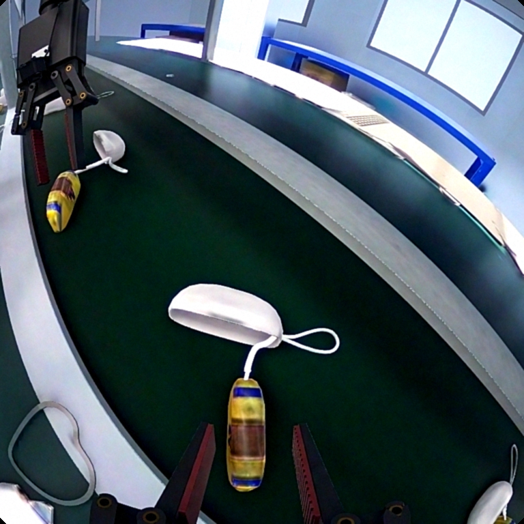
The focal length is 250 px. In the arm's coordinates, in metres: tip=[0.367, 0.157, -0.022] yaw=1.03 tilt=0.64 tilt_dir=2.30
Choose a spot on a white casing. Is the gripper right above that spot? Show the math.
White casing: at (108, 151)
Going straight down, the gripper lands at: (251, 438)
Gap right in the image ≈ -0.211 m
Gap up in the image ≈ 0.307 m
Image right, in the arm's axes = (cos(yaw), sin(yaw)) = (cos(1.03), sin(1.03)) = (0.515, 0.857)
Image up, in the arm's axes = (-sin(yaw), cos(yaw)) = (-0.857, 0.515)
Move = gap right * image right + gap up * image up = -0.211 * (0.515, 0.857) + 0.307 * (-0.857, 0.515) = (-0.372, -0.023) m
Target = tip + move = (0.367, 0.157) + (-0.372, -0.023) = (-0.005, 0.134) m
Distance to move = sqrt((-0.372)^2 + (-0.023)^2) = 0.373 m
Lined up (within 0.02 m)? 0.373 >= 0.02, so no
